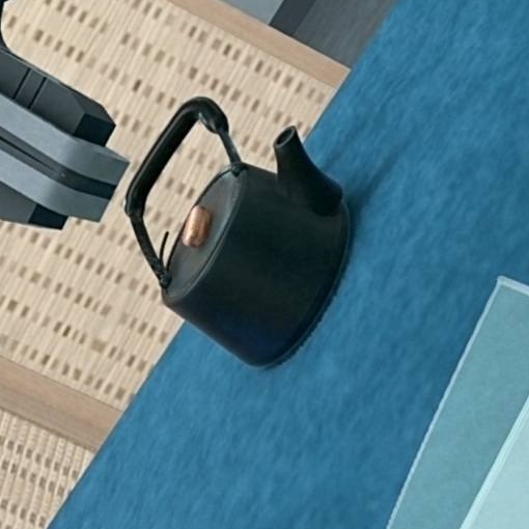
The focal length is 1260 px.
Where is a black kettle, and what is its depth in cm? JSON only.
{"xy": [245, 294], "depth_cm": 56.8}
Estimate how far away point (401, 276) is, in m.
0.513
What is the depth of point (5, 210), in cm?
23.8
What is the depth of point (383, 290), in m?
0.523
